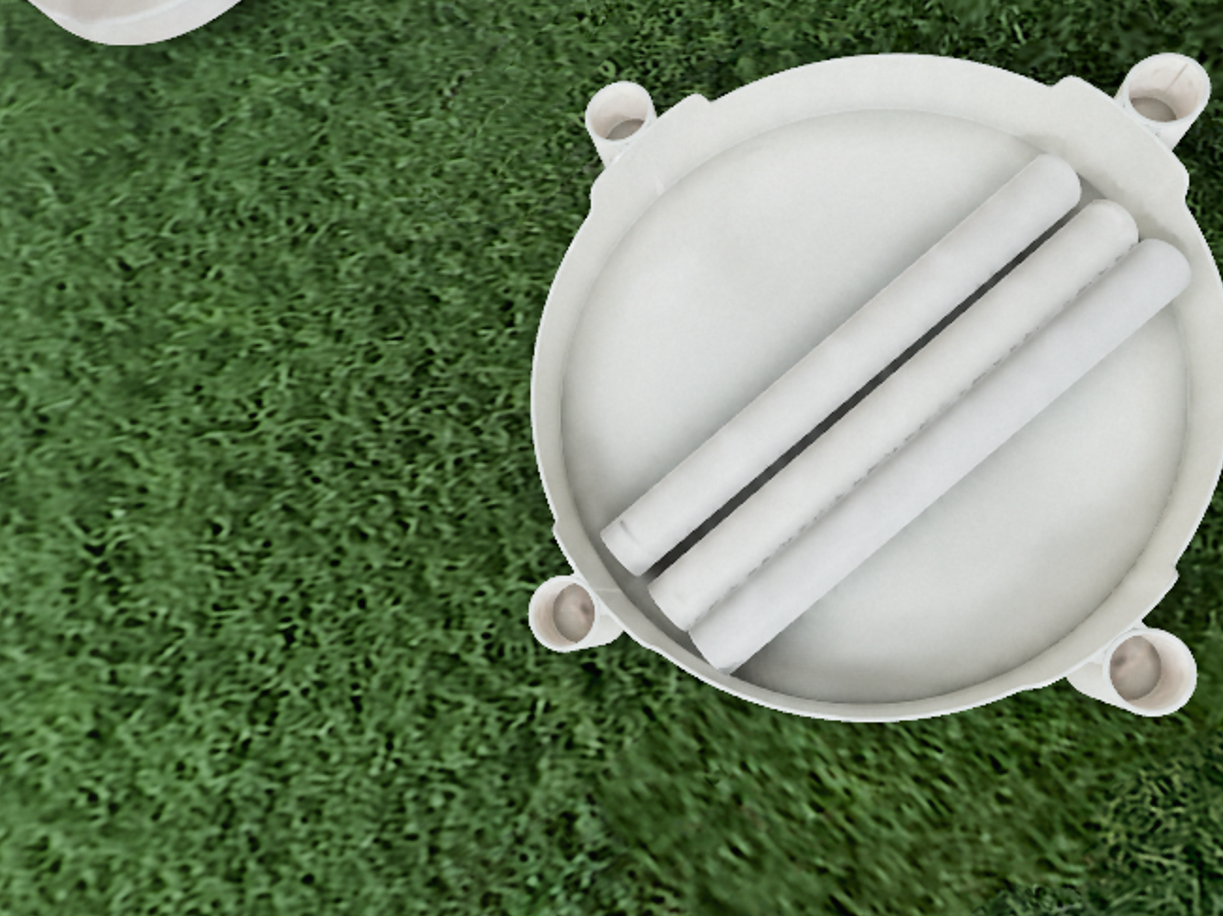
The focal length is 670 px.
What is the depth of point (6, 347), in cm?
45.4
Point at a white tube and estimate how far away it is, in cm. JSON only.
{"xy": [687, 503], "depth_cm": 32.3}
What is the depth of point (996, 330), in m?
0.31
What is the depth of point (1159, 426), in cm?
32.0
